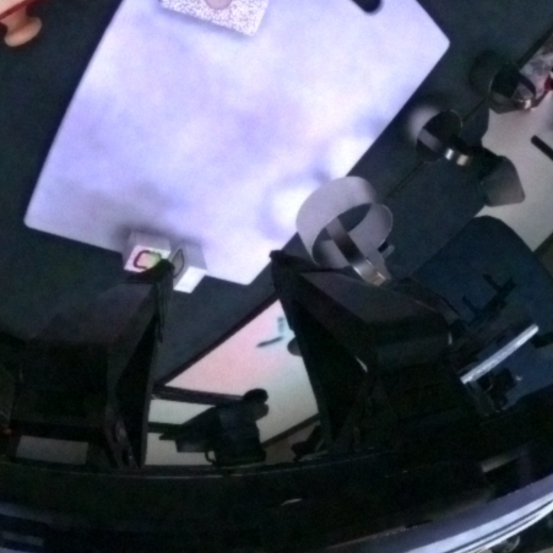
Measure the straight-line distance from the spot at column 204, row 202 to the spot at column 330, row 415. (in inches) Approximately 11.3 in
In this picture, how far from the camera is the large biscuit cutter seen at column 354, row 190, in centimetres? Approximately 29.5 cm
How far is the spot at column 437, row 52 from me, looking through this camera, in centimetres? Approximately 31.8 cm
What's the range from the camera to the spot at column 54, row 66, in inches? Approximately 8.7 in
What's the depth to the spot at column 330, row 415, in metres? Approximately 0.112 m
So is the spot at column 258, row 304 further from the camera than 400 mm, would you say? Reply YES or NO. YES
